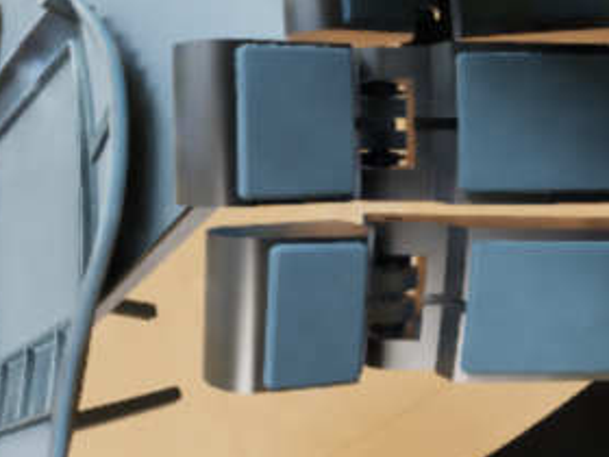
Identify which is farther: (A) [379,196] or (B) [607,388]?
(B) [607,388]

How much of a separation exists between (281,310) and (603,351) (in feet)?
0.186

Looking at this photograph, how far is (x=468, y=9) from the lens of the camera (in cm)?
10.8

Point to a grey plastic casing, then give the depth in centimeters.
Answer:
(18,227), 25.4 centimeters

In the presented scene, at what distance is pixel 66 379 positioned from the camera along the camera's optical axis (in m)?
0.169

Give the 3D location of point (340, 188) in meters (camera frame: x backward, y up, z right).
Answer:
(-0.087, 0.006, 0.005)

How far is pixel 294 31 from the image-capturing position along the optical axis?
105mm

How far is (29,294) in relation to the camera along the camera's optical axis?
235 mm

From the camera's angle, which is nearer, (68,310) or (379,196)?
(379,196)

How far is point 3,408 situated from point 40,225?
0.083m

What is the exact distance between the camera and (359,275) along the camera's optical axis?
0.089m

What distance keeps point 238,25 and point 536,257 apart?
13.3 centimetres

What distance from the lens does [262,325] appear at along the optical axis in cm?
8.7

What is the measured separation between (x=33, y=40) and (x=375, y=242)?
23.4cm

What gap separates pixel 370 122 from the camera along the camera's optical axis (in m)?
0.100

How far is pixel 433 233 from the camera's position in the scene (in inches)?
3.96

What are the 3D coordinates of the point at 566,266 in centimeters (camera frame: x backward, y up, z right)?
(-9.1, -0.7, 4.4)

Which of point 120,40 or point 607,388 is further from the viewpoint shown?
point 607,388
